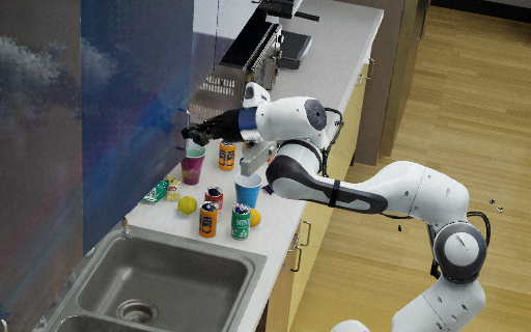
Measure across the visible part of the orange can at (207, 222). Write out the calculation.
Actual size: about 11.3 cm
Opposite edges: (207, 238), (209, 201)
Size in the image = sqrt((209 - 207)^2 + (238 - 201)^2) = 37 px
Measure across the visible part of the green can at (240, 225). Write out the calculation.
Actual size: about 11.3 cm
Opposite edges: (239, 240), (242, 203)
Size in the image = sqrt((242 - 239)^2 + (240 - 203)^2) = 37 px
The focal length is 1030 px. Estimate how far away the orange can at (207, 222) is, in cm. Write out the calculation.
Depth = focal length * actual size / size in the image = 1030 * 11.3 / 37 = 314.6 cm
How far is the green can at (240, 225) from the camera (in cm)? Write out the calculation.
Depth = focal length * actual size / size in the image = 1030 * 11.3 / 37 = 314.6 cm
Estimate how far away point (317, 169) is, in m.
2.204
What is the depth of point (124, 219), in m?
2.741
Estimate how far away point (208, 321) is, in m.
3.014
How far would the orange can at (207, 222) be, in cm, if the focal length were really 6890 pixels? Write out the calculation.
Depth = focal length * actual size / size in the image = 6890 * 11.3 / 37 = 2104.2 cm
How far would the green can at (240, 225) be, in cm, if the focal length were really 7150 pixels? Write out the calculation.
Depth = focal length * actual size / size in the image = 7150 * 11.3 / 37 = 2183.6 cm
